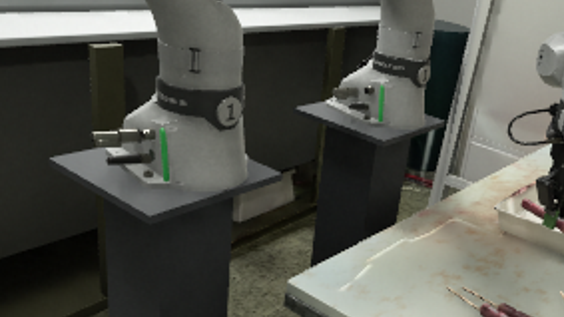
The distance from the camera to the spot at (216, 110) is 0.85 meters.
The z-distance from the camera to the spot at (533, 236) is 1.12 meters.
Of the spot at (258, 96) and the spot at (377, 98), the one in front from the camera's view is the spot at (377, 98).
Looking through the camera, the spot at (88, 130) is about 2.02 meters away.
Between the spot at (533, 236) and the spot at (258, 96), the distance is 1.57 meters.
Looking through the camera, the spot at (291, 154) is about 2.79 meters away.
